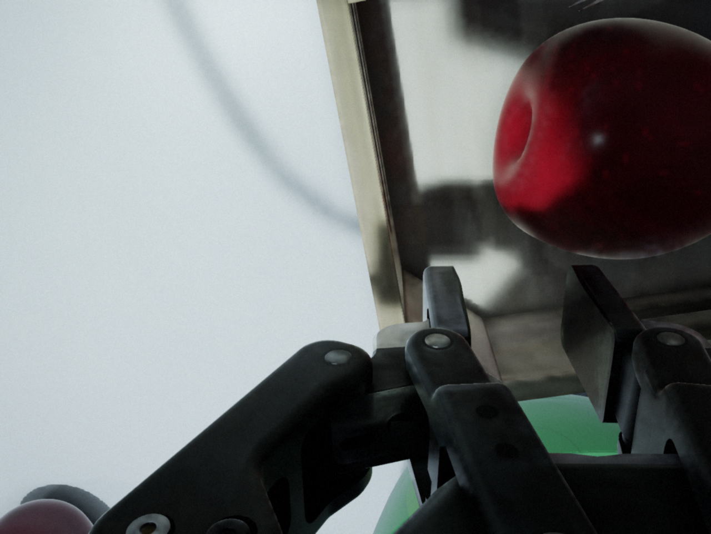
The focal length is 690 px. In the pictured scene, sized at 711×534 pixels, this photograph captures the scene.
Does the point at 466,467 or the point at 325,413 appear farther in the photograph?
the point at 325,413

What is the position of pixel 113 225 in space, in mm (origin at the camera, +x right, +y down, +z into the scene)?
(-96, -17, 275)

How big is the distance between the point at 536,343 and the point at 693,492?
0.168m

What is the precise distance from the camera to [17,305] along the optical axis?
0.952ft

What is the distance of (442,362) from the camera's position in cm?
11.9

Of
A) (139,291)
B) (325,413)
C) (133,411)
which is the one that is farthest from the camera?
(133,411)

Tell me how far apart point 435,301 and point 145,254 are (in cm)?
16.7

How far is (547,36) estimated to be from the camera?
0.785 feet

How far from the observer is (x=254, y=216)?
0.891 ft

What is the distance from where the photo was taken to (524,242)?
0.268 m

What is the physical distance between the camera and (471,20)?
9.38 inches

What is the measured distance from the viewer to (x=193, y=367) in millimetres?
299

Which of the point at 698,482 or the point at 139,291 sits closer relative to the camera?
the point at 698,482

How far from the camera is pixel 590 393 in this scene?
149 mm

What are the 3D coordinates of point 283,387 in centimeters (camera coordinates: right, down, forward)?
(-1.2, 2.0, 11.3)

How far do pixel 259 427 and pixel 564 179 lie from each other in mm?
122

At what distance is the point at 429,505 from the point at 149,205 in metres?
0.210
